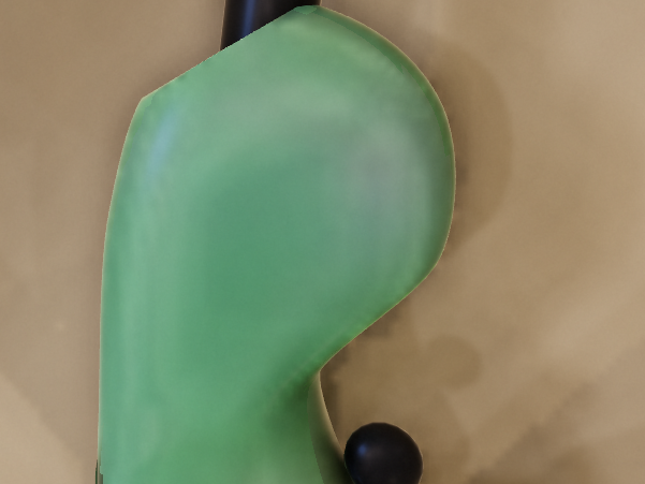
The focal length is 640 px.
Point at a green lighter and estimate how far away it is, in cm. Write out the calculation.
Location: (314, 211)
Edges: (102, 271), (395, 305)
Span in the image = sqrt((395 - 102)^2 + (305 - 271)^2) = 295 px
Actual span: about 3.2 cm
Distance from the camera = focal length * actual span / span in the image = 640 * 3.2 / 295 = 6.9 cm
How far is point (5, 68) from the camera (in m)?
0.091
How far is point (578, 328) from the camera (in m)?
0.111
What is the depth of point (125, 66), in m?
0.091
